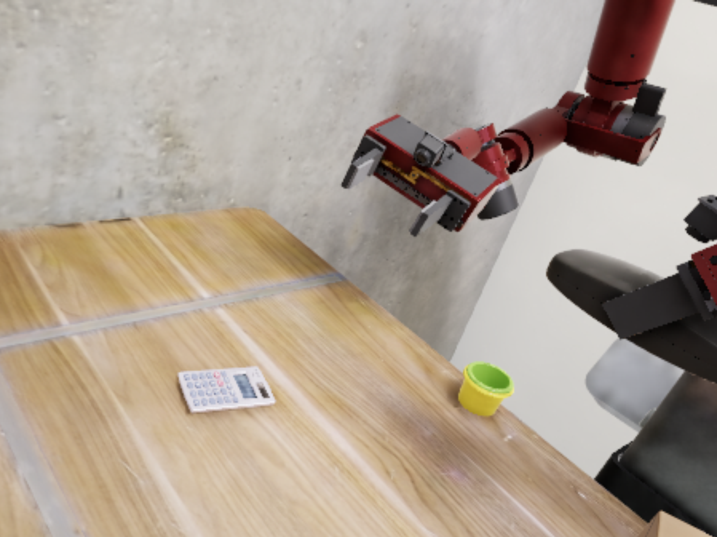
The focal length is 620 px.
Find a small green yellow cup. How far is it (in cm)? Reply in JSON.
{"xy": [487, 381], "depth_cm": 69.0}
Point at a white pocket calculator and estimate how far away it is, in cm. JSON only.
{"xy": [225, 395], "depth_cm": 59.9}
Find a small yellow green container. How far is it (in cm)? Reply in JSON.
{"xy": [475, 401], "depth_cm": 66.2}
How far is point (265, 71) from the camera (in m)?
0.874
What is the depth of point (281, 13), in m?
0.838
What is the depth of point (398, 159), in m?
0.692
